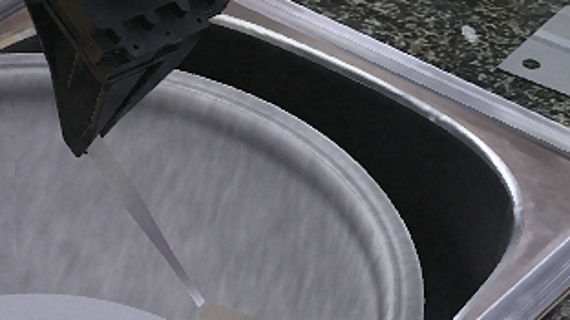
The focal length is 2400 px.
Q: Report the depth value at point [346, 273]. In centimeters, please. Just the number.
A: 118.7
Q: Quick one: depth of point [46, 236]? In centimeters, please. Just the number.
A: 128.1
Q: Tell me the depth offset from point [66, 28] to point [179, 207]. In centimeters, please. Just the number.
A: 23.1
Q: Give me the depth of point [143, 21]. In centimeters, please. Just the number.
A: 103.6
